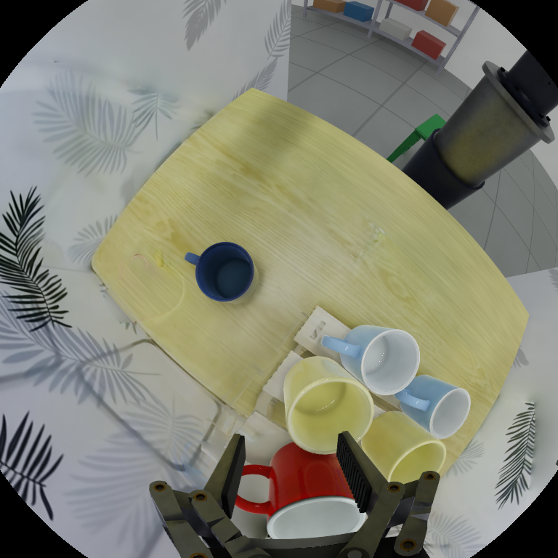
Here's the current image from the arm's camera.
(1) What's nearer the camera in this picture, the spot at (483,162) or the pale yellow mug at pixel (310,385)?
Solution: The pale yellow mug at pixel (310,385)
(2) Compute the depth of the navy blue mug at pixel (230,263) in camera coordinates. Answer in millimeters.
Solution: About 390 mm
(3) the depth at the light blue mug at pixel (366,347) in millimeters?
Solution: About 239 mm
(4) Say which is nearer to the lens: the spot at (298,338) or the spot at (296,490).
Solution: The spot at (296,490)
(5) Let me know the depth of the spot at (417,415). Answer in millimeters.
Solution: About 258 mm
